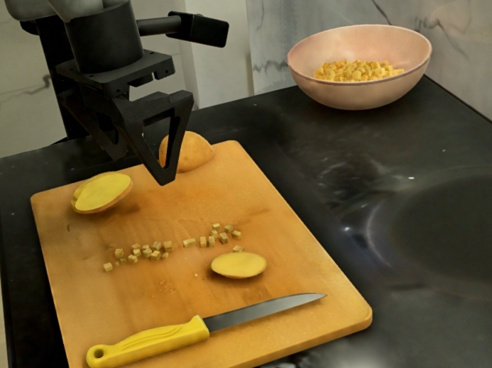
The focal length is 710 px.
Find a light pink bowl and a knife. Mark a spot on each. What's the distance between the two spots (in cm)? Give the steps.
Light pink bowl: at (387, 42), depth ≈ 90.4 cm
Knife: at (147, 345), depth ≈ 54.2 cm
Offset across the image ≈ 43.0 cm
Depth offset = 90.4 - 54.2 = 36.2 cm
Distance = √(offset across the image² + depth offset²) = √(43.0² + 36.2²) = 56.2 cm
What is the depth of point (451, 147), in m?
0.76
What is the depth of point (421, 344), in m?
0.54
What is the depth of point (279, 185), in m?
0.74
